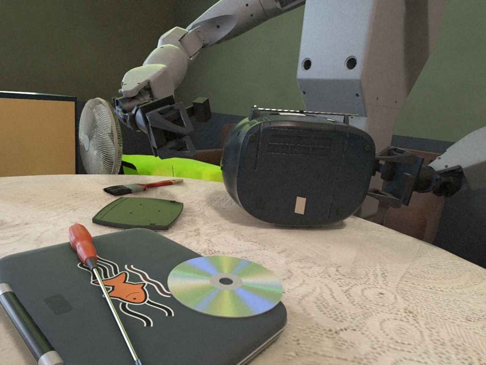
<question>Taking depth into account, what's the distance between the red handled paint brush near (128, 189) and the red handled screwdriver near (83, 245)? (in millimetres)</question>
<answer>369</answer>
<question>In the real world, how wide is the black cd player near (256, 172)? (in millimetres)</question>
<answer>271</answer>
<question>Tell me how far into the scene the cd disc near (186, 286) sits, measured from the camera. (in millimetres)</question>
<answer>319</answer>
